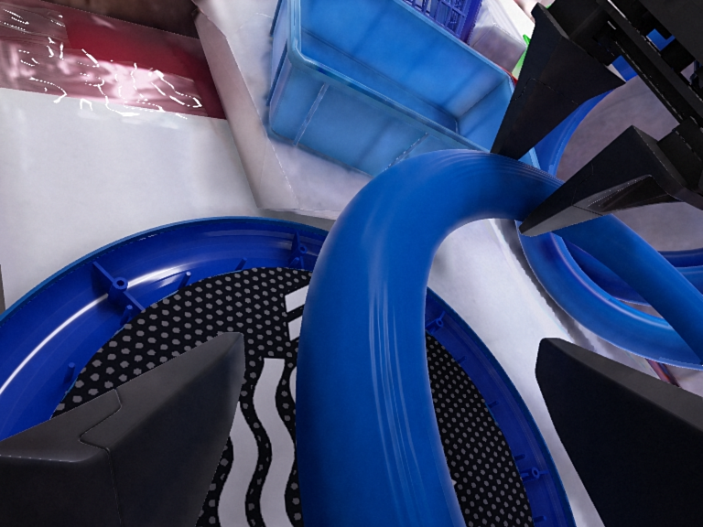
### Work out how far the spot at pixel (482, 60) is from the camera's viewpoint.
around 380 mm

### Work out how far the spot at pixel (119, 37) is from the camera's viewpoint.
around 321 mm

### Work out how far the spot at pixel (149, 12) is from the camera's viewpoint.
around 338 mm

### Work out how far the spot at pixel (191, 149) is from the camera's viewpoint.
around 294 mm

### Work out how far the spot at pixel (232, 19) is from the camera's viewpoint.
around 332 mm

### Work out how far the spot at pixel (265, 427) is from the camera's viewpoint.
around 197 mm

### What is the distance between the spot at pixel (232, 19) and the spot at pixel (149, 12), measured point to point?
around 63 mm

### Depth reading at the spot at pixel (277, 392)?
around 209 mm

